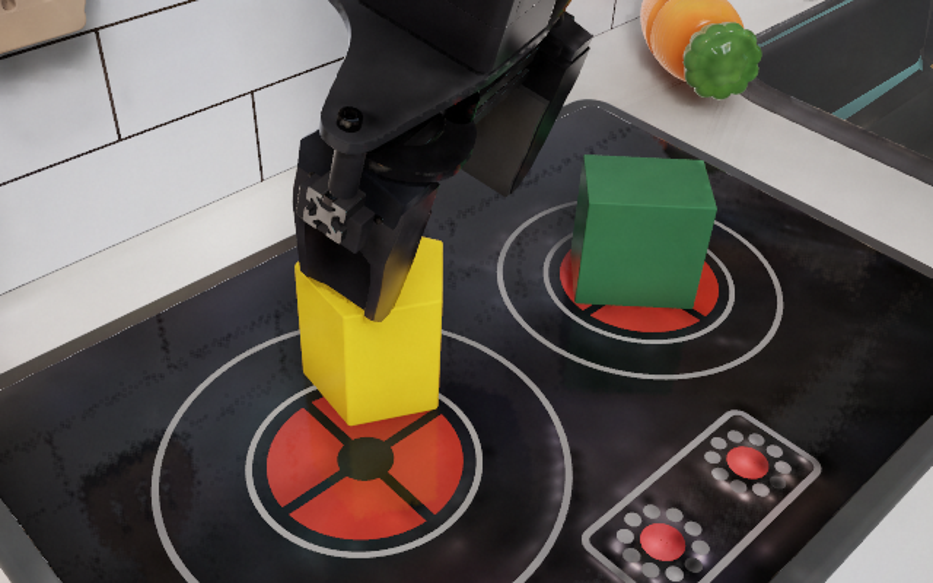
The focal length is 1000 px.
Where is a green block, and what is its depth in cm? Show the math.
Position in the image: (621, 198)
Edges: (640, 305), (647, 157)
Size in the image = sqrt((647 - 640)^2 + (305 - 157)^2) = 148 px
Physical size: about 4.5 cm
Distance from the camera = focal length * physical size / size in the image = 1000 * 4.5 / 148 = 30.4 cm
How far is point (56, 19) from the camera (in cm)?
25.6
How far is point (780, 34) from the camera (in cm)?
46.6
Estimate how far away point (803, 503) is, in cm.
25.4
